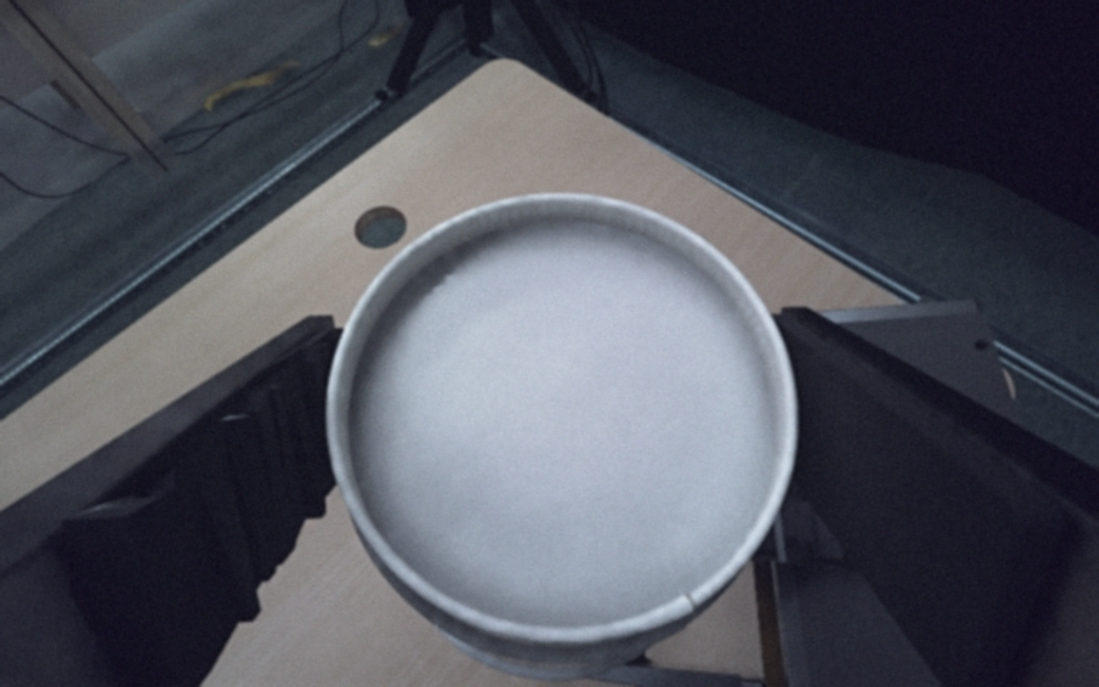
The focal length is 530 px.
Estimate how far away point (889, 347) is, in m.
0.200
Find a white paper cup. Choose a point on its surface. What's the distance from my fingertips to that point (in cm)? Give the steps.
Where the fingertips would meet: pixel (557, 373), depth ~ 8.4 cm
White paper cup: pixel (647, 434), depth ~ 7.1 cm
Forward = object depth - fingertip depth = 7.1 - 8.4 = -1.3 cm
Right of the fingertips ~ 1.2 cm
Down from the fingertips ~ 0.7 cm
Distance = sqrt(forward**2 + right**2 + down**2) = sqrt((-1.3)**2 + 1.2**2 + 0.7**2) = 1.9 cm
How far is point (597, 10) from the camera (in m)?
1.581
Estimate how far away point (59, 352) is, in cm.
125.7
